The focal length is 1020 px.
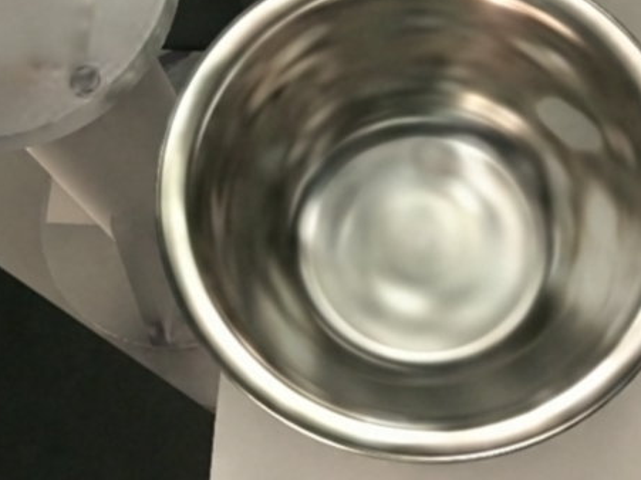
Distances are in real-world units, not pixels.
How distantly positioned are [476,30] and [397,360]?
9.5 centimetres

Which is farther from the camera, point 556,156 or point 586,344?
point 556,156

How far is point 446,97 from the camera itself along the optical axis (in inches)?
11.98

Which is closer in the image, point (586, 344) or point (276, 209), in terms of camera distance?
point (586, 344)

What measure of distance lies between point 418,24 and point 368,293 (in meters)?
0.077

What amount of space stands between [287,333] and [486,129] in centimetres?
8.8

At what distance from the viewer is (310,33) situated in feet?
0.910

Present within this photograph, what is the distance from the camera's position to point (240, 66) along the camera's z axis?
0.882ft

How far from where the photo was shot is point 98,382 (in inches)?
22.83

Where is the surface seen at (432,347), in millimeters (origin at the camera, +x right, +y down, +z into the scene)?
(32, 31, 289)

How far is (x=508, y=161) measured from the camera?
303 mm

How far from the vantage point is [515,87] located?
0.291 m

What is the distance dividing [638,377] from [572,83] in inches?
3.32

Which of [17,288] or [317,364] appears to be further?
[17,288]

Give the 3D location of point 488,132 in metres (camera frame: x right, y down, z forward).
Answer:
(0.050, -0.032, 0.305)

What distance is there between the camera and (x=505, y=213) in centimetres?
29.8

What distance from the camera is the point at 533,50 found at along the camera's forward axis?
10.93 inches
